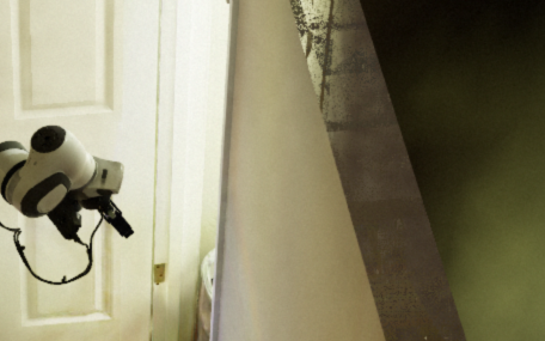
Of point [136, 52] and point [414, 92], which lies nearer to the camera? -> Point [414, 92].
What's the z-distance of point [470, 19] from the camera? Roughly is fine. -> About 3.8m.
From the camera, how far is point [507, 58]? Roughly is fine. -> About 3.9m.
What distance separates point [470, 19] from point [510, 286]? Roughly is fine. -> About 0.8m.
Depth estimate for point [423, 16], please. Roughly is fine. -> About 3.8m.
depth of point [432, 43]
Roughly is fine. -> About 3.8m.
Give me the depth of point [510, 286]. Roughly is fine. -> About 4.3m.
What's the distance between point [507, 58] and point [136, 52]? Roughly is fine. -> About 1.5m.
